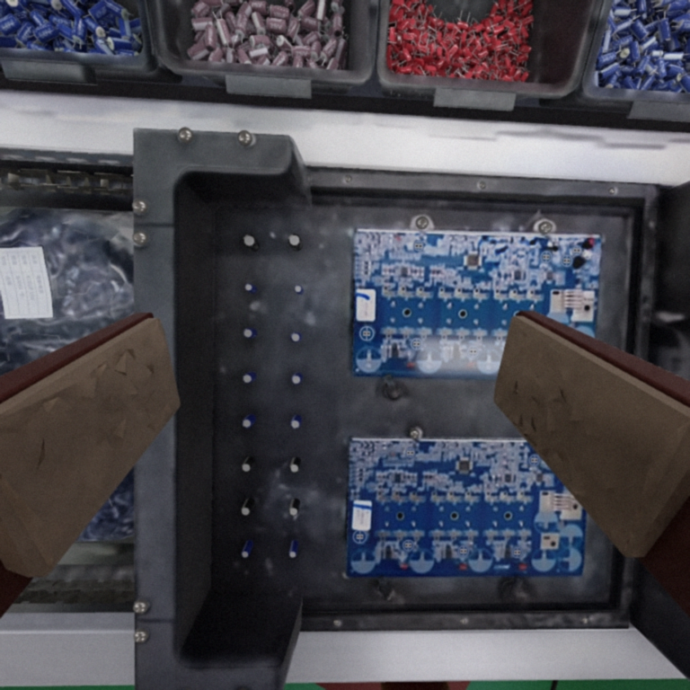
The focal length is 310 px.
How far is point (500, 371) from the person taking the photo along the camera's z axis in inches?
2.91

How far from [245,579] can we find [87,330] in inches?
9.62

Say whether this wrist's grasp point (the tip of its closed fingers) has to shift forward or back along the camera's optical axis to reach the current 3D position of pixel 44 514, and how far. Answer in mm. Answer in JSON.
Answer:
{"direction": "back", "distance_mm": 33}

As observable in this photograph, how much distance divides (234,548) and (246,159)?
23.5cm

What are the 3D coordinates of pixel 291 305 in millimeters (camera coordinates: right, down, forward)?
(-35, -25, 204)

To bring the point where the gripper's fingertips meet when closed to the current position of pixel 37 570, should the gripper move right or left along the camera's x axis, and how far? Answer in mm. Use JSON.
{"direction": "left", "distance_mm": 37}

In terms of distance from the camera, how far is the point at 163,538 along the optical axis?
16.0 cm

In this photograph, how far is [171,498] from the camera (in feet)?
0.522

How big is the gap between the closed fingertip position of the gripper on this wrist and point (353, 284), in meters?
0.139

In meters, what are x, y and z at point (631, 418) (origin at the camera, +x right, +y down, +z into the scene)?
(0.037, 0.010, 0.041)

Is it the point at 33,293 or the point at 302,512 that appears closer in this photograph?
the point at 302,512

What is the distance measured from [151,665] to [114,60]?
12.63 inches

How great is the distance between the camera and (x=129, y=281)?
288 mm

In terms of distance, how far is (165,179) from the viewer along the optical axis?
0.152 meters

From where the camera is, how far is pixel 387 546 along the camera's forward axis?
212 mm

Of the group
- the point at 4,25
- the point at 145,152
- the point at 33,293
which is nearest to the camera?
the point at 145,152

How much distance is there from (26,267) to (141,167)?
0.686ft

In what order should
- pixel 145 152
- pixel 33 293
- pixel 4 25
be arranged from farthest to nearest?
1. pixel 33 293
2. pixel 4 25
3. pixel 145 152

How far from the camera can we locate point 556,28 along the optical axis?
19.0cm

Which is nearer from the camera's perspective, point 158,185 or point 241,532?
point 158,185

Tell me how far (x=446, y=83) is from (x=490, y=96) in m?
0.028

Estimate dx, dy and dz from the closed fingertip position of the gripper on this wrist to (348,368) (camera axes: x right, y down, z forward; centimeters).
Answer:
(0.3, 1.2, 13.5)

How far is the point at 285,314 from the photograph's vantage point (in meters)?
0.204

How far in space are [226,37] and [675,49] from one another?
286 mm

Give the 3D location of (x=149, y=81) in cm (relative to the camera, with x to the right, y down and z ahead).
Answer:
(-13.8, -18.6, 22.1)

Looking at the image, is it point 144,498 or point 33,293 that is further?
point 33,293

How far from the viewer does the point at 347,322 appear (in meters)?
0.205
